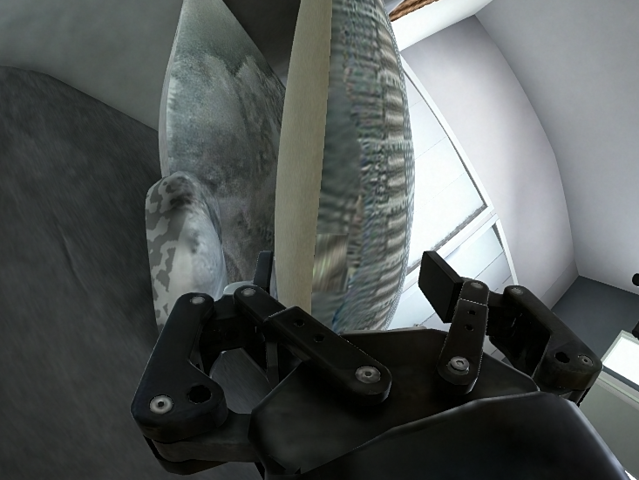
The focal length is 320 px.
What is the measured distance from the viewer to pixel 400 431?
0.04 meters

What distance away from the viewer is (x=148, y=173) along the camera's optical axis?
35.3cm

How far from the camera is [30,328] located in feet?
0.32

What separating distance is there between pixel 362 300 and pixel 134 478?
17.8 centimetres

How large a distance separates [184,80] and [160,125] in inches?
1.31

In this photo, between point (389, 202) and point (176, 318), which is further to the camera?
point (389, 202)

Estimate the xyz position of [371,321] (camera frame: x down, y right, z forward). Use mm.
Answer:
(61, 39, 230)

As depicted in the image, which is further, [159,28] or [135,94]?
[135,94]

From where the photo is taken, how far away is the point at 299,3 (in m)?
0.26

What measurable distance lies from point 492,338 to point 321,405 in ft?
0.31

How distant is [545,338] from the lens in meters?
0.09

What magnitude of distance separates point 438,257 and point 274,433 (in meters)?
0.12

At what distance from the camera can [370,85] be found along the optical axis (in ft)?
0.52

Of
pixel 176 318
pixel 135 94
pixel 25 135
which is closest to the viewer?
pixel 176 318

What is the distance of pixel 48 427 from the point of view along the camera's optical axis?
87 millimetres

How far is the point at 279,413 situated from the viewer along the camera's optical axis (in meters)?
0.07

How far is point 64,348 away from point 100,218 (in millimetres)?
109

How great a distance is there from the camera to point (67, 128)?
20.2 cm

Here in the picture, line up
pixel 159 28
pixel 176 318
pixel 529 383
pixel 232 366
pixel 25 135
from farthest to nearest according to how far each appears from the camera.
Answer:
pixel 159 28, pixel 232 366, pixel 25 135, pixel 176 318, pixel 529 383

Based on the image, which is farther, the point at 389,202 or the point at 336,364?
the point at 389,202

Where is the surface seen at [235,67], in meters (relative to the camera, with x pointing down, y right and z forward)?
(-0.139, -0.067, 0.224)

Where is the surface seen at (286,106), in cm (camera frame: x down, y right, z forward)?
(-8.9, -2.2, 19.7)
